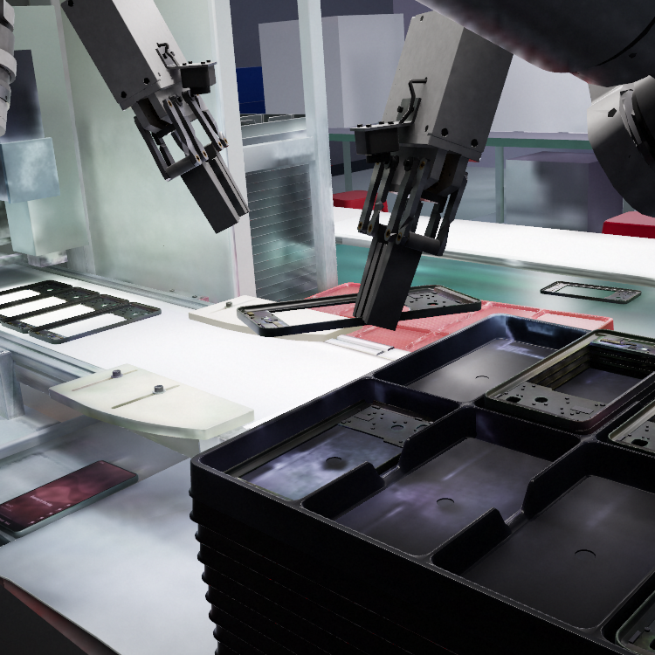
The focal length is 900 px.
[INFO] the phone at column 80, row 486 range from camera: 1.018 metres
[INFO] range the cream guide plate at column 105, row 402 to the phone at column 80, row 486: 0.140 metres
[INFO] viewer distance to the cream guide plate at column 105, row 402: 0.935 metres
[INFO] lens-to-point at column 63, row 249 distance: 1.346 metres
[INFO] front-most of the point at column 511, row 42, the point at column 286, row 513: The point at column 511, row 42
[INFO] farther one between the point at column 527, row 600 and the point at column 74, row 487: The point at column 74, row 487
